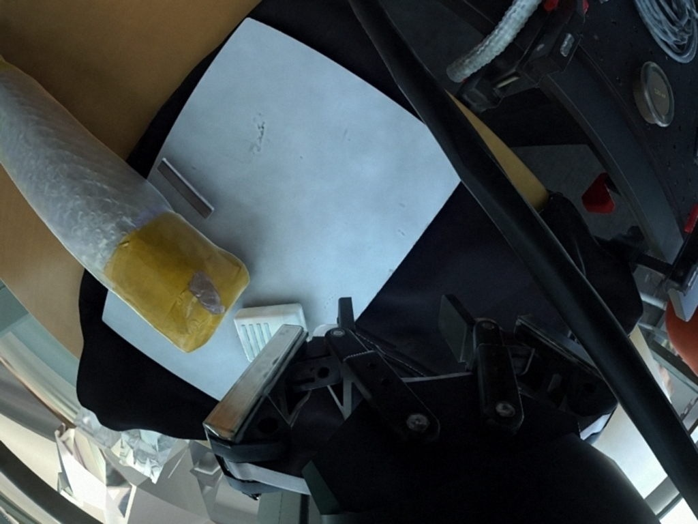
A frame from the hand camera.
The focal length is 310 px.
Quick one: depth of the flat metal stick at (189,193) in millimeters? 198 mm
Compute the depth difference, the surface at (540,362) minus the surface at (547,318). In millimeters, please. -117 mm
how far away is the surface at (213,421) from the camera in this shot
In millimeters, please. 67 mm
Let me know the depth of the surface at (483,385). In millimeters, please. 82 mm
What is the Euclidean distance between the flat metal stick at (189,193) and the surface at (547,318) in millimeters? 310 mm
